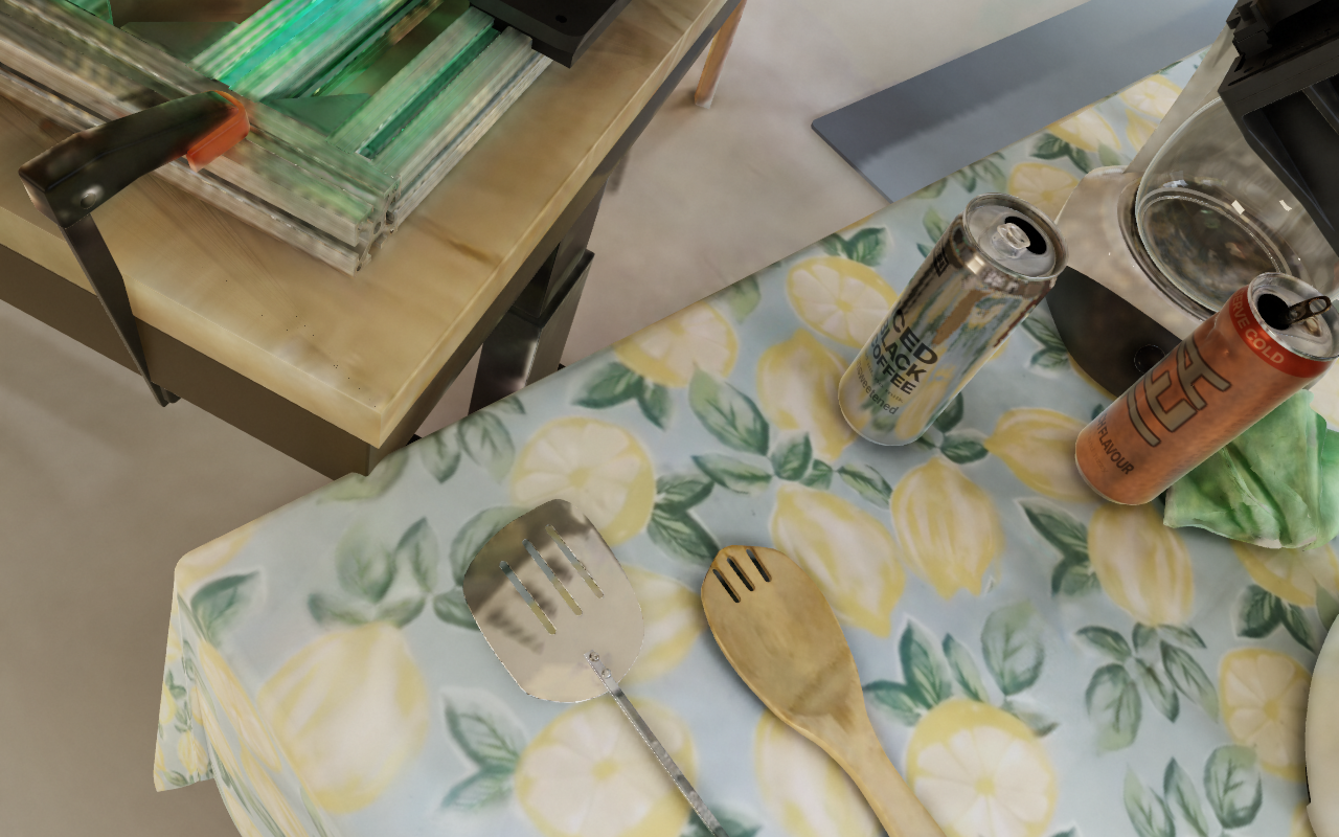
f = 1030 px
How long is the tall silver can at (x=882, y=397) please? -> About 15.3 centimeters.
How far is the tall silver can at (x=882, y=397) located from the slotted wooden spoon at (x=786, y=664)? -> About 15.6 centimeters.
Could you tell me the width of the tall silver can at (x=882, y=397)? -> About 5.6 centimeters.
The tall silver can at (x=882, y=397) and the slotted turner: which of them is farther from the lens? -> The tall silver can.
